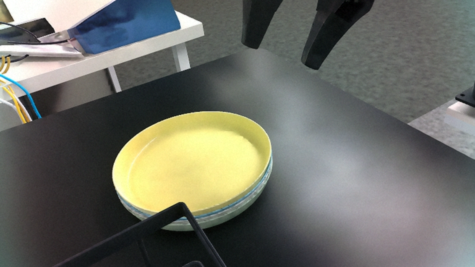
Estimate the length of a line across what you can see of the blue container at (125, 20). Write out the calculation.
Actual size ≈ 24.4 cm
Opposite edges: (69, 37), (173, 6)
Apparent size = √((173 − 69)² + (37 − 6)²) = 109 px
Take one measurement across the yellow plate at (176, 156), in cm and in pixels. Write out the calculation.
Actual size ≈ 18.4 cm
Opposite edges: (113, 184), (270, 144)
Apparent size = √((270 − 113)² + (184 − 144)²) = 162 px
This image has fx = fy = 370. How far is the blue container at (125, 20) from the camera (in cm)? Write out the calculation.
Depth = focal length × actual size / apparent size = 370 × 24.4 / 109 = 82.8 cm
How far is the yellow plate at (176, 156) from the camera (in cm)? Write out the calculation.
Depth = focal length × actual size / apparent size = 370 × 18.4 / 162 = 42.0 cm
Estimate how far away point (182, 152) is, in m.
0.459
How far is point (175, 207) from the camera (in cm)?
23.3
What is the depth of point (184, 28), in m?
0.909
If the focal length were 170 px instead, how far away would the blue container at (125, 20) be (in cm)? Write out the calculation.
Depth = focal length × actual size / apparent size = 170 × 24.4 / 109 = 38.1 cm
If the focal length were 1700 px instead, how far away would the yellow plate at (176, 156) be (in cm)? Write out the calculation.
Depth = focal length × actual size / apparent size = 1700 × 18.4 / 162 = 193.1 cm
